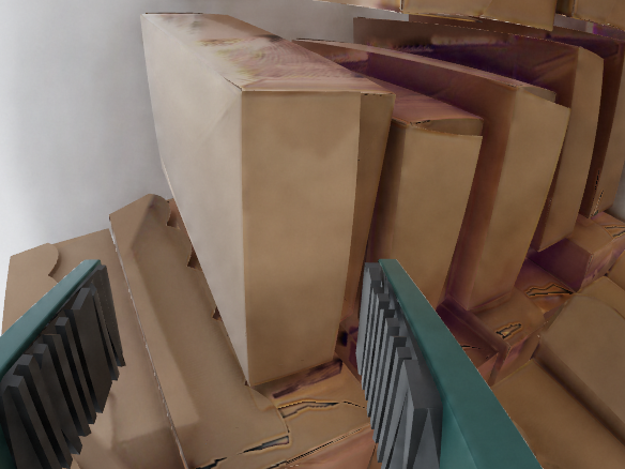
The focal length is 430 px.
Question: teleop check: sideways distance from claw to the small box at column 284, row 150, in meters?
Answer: Right by 0.010 m

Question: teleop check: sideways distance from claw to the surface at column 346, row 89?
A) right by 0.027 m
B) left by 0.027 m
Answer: A) right by 0.027 m

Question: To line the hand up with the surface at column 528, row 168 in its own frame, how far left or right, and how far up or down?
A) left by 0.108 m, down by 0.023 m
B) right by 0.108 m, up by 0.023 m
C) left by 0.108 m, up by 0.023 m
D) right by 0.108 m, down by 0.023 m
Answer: B) right by 0.108 m, up by 0.023 m

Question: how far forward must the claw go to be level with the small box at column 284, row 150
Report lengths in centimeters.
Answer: 1.8 cm

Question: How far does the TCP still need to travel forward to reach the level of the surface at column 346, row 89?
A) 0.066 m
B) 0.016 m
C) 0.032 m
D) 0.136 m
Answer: C) 0.032 m

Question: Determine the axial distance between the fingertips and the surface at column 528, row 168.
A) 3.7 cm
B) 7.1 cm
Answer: B) 7.1 cm

